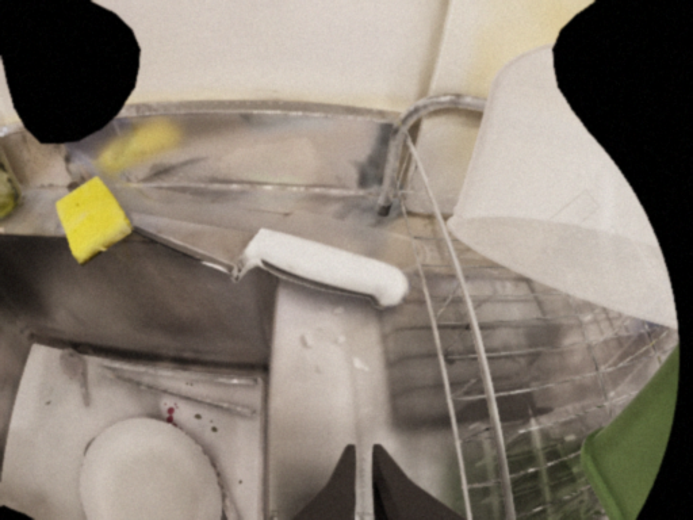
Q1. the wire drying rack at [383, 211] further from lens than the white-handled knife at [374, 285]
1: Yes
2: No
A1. 1: Yes

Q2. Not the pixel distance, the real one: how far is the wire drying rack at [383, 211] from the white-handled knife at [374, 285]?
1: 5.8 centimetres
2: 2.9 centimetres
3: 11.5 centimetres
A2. 3: 11.5 centimetres

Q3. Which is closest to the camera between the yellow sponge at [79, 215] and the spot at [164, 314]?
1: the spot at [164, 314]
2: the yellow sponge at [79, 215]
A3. 2: the yellow sponge at [79, 215]

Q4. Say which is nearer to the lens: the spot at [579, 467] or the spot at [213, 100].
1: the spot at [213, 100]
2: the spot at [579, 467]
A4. 2: the spot at [579, 467]

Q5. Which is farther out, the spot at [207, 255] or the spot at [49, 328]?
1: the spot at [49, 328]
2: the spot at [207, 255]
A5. 1: the spot at [49, 328]

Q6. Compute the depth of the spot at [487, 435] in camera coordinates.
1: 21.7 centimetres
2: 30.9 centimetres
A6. 1: 21.7 centimetres

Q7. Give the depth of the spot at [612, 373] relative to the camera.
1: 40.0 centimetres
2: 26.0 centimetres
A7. 2: 26.0 centimetres

